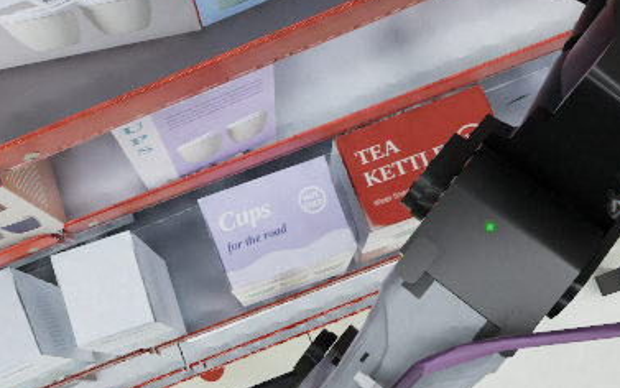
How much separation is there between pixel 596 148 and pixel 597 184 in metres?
0.03

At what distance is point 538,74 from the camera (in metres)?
1.29

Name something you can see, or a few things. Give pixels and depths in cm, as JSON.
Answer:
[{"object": "lavender cup box", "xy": [272, 219], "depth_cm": 97.2}]

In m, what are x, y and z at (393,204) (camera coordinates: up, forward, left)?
(-0.011, 1.002, -0.085)

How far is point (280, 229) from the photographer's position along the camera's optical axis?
3.180 feet

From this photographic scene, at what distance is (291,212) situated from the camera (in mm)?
973

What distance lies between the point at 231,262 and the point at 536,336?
57.2cm

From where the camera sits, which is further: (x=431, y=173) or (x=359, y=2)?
(x=359, y=2)

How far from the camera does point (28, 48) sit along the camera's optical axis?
1.915 feet

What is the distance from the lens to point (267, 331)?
5.047 feet

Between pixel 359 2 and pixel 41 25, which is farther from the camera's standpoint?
pixel 359 2

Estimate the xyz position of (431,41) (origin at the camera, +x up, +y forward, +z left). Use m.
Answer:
(0.146, 0.943, -0.116)

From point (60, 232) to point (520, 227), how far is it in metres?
0.59

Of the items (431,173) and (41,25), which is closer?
(431,173)

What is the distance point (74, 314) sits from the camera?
97.1 cm

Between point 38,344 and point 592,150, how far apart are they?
0.70 metres

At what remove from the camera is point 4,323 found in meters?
0.97

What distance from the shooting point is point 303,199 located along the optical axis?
97.6 centimetres
